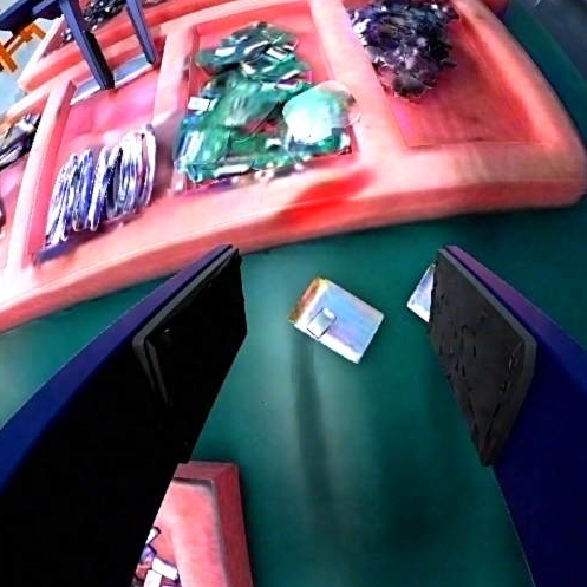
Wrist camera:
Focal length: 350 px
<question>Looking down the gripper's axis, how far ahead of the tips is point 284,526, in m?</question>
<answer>0.005 m</answer>
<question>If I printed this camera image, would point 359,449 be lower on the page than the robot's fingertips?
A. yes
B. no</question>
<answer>A</answer>
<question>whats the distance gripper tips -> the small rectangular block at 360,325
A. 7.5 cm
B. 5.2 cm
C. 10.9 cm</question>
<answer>A</answer>
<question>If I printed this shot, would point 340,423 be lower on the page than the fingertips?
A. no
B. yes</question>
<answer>B</answer>
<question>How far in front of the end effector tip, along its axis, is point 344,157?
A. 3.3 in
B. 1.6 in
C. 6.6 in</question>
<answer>A</answer>
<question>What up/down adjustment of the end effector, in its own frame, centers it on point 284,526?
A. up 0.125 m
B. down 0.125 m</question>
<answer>B</answer>
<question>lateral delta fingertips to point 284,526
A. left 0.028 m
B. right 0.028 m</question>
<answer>A</answer>
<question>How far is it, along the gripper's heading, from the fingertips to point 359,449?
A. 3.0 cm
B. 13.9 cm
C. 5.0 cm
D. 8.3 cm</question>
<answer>A</answer>
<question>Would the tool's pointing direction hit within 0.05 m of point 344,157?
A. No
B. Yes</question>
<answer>B</answer>
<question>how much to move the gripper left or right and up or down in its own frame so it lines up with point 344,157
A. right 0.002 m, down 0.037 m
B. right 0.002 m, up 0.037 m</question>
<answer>B</answer>
